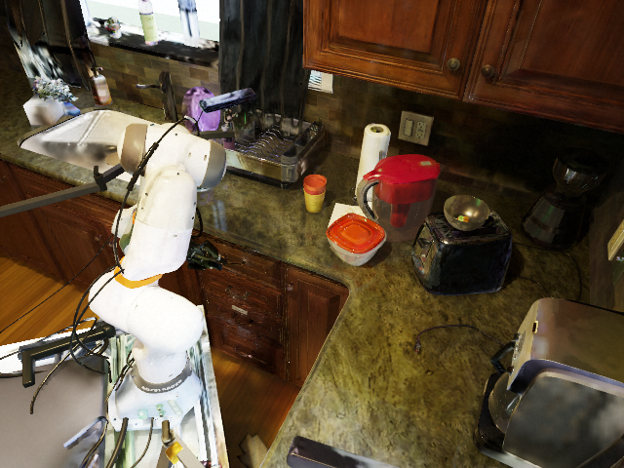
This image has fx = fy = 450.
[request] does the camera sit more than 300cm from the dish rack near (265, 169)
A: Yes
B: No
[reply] B
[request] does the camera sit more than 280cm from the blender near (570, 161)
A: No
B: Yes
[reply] A
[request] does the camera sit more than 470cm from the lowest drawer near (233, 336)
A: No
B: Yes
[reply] A
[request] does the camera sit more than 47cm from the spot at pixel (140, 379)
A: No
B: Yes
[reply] B
